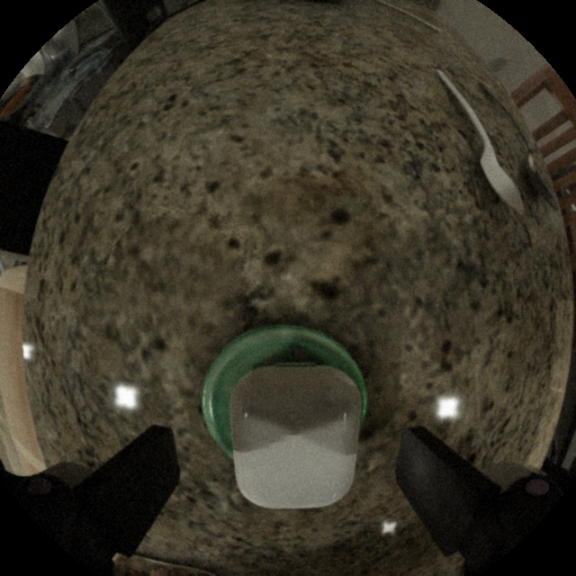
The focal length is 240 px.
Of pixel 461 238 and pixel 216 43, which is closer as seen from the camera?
pixel 461 238

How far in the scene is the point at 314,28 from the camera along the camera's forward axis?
0.444 ft

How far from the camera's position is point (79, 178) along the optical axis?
11.3cm

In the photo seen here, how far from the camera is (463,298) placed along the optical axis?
0.348 ft

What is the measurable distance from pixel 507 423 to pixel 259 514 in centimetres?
17.5

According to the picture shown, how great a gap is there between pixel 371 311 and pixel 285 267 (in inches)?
1.75

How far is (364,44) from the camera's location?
0.132 meters

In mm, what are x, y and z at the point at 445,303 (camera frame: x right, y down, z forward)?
(82, 8, 106)

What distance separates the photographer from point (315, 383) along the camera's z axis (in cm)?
6.7

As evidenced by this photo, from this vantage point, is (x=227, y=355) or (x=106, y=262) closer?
(x=227, y=355)

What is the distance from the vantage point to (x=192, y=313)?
104mm

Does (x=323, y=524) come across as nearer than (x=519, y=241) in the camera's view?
Yes

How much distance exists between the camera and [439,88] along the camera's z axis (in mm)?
127

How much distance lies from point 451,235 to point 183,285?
145 mm

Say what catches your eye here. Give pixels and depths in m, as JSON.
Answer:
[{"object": "white rounded block", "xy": [297, 461], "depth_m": 0.061}, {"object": "white plastic spoon", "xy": [488, 166], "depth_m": 0.114}]

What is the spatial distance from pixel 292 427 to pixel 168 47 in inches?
12.93

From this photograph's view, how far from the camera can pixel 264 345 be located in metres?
0.088

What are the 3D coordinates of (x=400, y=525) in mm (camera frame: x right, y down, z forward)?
(75, 160, 89)
